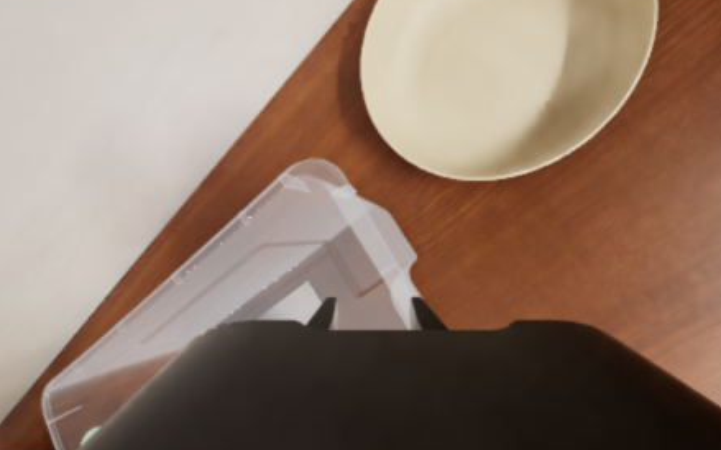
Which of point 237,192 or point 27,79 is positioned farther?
point 237,192

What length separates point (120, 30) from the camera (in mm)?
238

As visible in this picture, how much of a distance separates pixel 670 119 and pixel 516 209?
122 mm

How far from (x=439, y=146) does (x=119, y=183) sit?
0.33 m

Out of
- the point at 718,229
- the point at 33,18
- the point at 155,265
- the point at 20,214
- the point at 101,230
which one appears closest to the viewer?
the point at 33,18

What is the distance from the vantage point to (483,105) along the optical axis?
284 millimetres

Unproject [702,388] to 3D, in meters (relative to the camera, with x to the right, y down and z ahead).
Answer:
(0.249, 0.119, 0.229)

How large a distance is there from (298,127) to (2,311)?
41.5cm

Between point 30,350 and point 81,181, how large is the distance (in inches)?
14.55

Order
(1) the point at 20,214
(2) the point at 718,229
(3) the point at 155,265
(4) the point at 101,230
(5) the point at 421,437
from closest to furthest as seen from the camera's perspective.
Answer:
(5) the point at 421,437 → (2) the point at 718,229 → (1) the point at 20,214 → (4) the point at 101,230 → (3) the point at 155,265

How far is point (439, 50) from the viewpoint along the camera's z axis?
0.980 feet

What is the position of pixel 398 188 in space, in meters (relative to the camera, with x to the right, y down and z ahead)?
(0.038, -0.036, 0.319)

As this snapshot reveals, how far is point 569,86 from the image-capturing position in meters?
0.26

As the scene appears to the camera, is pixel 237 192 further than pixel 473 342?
Yes

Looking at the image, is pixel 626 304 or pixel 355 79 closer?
pixel 626 304

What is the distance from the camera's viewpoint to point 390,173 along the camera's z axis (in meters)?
0.32

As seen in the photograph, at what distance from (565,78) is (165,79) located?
0.34m

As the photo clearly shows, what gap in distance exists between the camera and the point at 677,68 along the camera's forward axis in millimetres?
237

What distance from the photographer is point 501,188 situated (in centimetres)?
28.2

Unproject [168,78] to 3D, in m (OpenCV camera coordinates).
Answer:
(-0.166, -0.127, 0.287)

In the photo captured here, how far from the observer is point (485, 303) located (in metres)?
0.29

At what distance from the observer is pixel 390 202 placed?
32.2 centimetres

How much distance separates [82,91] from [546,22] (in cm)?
37.0
